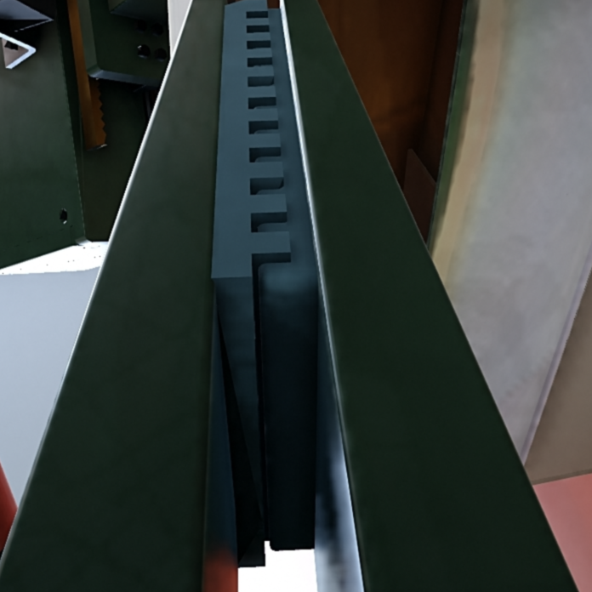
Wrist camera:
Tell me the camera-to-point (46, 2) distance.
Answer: 22.2cm
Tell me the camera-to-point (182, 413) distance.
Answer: 3.1cm
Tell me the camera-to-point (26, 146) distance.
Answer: 25.2cm
